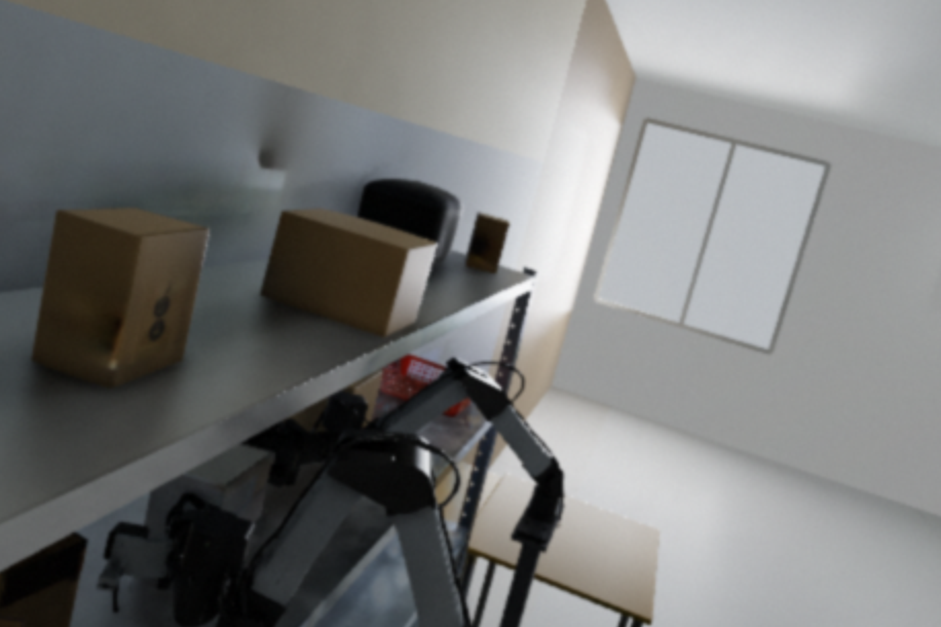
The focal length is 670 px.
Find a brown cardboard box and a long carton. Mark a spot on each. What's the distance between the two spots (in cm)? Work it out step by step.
Brown cardboard box: at (120, 284), depth: about 61.1 cm
Long carton: at (362, 286), depth: about 99.8 cm
Difference across the image: about 12.5 cm
Depth difference = 99.8 - 61.1 = 38.7 cm
Total distance = sqrt(difference across the image^2 + depth difference^2) = sqrt(12.5^2 + 38.7^2) = 40.7 cm
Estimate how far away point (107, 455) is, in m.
0.523
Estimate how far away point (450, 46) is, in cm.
187.1
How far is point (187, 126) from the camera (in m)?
1.012
